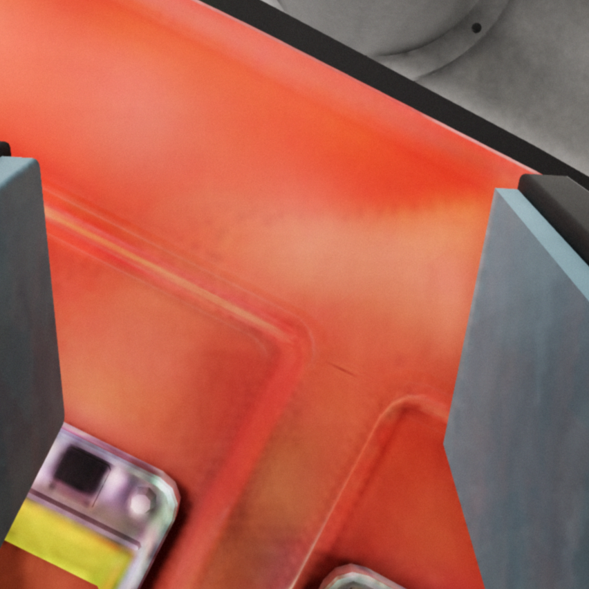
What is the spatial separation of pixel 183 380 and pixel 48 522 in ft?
0.10

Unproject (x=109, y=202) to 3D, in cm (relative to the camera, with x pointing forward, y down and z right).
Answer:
(9.3, -1.2, -2.5)

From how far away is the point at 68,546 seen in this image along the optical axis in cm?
10.8

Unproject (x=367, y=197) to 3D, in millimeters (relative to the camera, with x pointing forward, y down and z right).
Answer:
(93, -13, 10)

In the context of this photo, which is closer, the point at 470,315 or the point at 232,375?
the point at 470,315

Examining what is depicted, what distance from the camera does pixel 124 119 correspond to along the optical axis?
0.303 feet

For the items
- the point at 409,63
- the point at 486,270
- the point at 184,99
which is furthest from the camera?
the point at 409,63

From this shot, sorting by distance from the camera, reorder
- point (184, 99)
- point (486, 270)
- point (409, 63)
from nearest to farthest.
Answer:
point (486, 270)
point (184, 99)
point (409, 63)

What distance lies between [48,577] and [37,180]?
0.252 ft

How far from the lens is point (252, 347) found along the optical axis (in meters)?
0.11

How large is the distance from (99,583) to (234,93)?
0.08 metres

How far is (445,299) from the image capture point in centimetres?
9.4

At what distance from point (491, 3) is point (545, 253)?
0.47 meters

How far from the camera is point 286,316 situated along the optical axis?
0.309 feet

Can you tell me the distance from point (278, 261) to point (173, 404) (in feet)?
0.10

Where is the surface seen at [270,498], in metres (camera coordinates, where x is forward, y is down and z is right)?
(0.095, 0.028, -0.003)

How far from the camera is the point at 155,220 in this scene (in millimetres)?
93

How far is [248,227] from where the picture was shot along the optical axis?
0.09 meters

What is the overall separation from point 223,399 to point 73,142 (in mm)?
45

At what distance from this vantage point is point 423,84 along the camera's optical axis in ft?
1.55

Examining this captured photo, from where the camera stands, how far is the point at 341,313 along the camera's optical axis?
94 millimetres

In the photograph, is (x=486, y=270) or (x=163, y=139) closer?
(x=486, y=270)

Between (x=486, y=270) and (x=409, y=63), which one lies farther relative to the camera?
(x=409, y=63)
